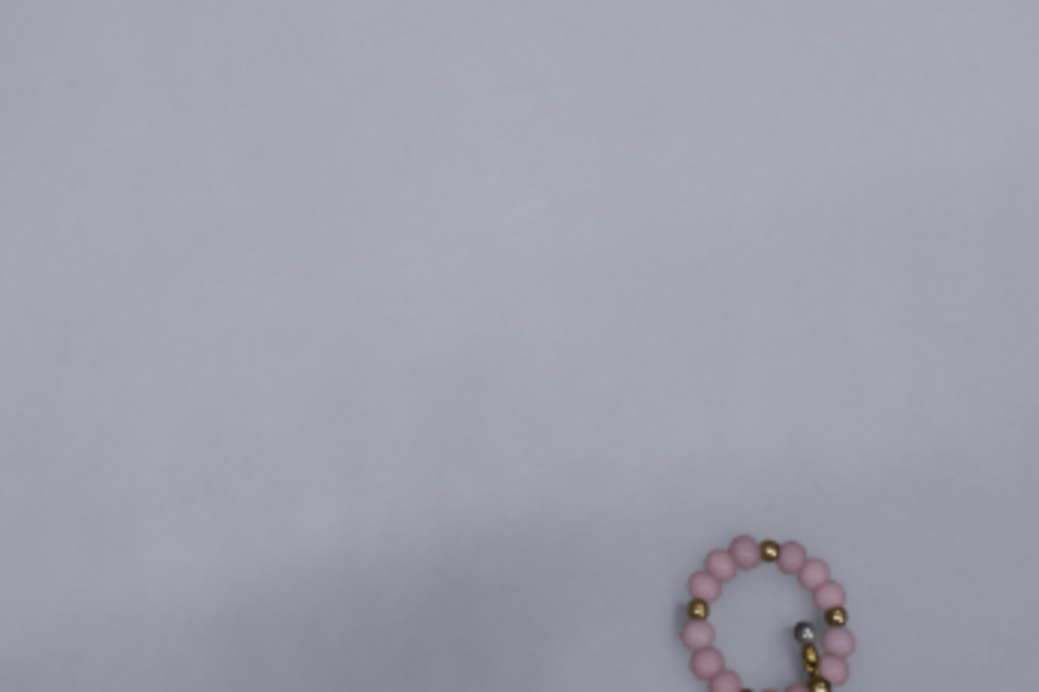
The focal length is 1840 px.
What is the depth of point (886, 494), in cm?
28.3
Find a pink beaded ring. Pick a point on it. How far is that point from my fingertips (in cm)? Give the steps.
Where the fingertips would meet: at (474, 551), depth ≈ 12.7 cm
Pink beaded ring: at (708, 660), depth ≈ 26.2 cm
Forward = object depth - fingertip depth = 26.2 - 12.7 = 13.5 cm
Right of the fingertips ≈ 3.4 cm
Down from the fingertips ≈ 4.6 cm
Distance = √(forward² + right² + down²) = √(13.5² + 3.4² + 4.6²) = 14.7 cm
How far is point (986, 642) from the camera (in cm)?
27.4
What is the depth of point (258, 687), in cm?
25.7
